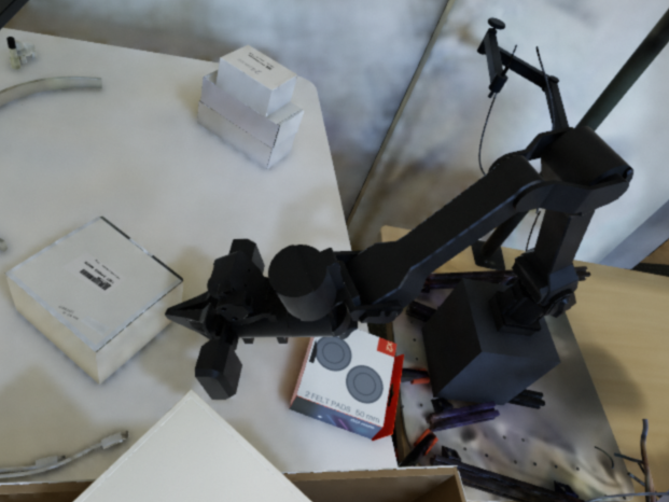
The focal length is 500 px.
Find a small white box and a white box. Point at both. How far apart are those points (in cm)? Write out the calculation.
Small white box: pixel (244, 142), depth ~ 90.5 cm
White box: pixel (97, 288), depth ~ 58.0 cm
Difference in the image plane ~ 25.6 cm
Depth difference = 90.5 - 58.0 = 32.5 cm
Straight-line distance = sqrt(difference in the image plane**2 + depth difference**2) = sqrt(25.6**2 + 32.5**2) = 41.4 cm
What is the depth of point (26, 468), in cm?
50.5
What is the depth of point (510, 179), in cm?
47.4
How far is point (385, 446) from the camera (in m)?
0.625
